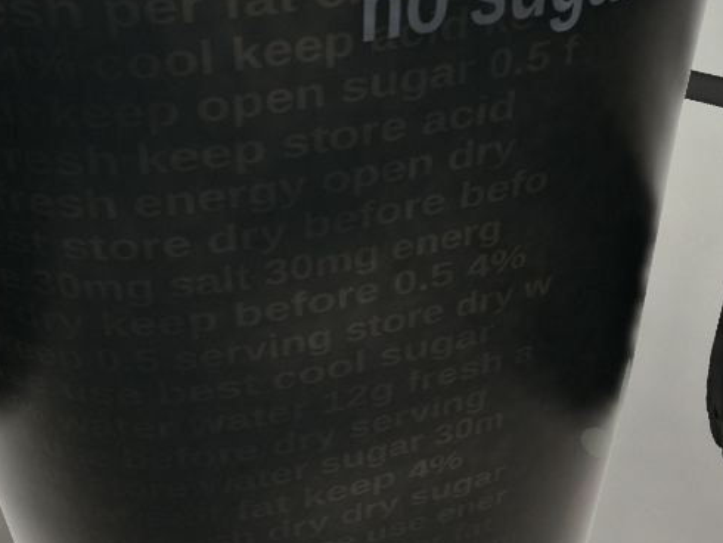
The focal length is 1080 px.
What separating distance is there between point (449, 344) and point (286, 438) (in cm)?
1.4

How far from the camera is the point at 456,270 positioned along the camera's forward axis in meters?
0.079

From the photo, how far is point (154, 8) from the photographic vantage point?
0.197 feet

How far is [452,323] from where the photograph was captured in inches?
3.21

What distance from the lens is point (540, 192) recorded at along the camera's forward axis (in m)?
0.078

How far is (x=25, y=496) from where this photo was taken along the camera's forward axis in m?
0.089

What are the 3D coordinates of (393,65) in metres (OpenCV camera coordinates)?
(0.002, -0.013, 0.067)

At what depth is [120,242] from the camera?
0.070 meters

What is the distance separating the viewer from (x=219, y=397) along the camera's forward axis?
78mm

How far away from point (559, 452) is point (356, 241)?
3.4 cm

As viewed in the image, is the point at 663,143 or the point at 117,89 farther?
the point at 663,143

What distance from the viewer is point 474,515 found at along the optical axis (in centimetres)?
9.6

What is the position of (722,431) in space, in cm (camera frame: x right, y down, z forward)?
(4.0, 1.8, 12.1)

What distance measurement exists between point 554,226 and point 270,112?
1.00 inches

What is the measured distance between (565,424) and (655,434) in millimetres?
94

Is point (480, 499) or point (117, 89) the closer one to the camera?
point (117, 89)

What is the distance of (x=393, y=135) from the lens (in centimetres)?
7.0

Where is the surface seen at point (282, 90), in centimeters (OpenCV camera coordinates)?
(-0.5, -1.1, 6.5)

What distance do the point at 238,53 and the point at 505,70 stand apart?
0.018m

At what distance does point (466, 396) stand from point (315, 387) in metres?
0.013
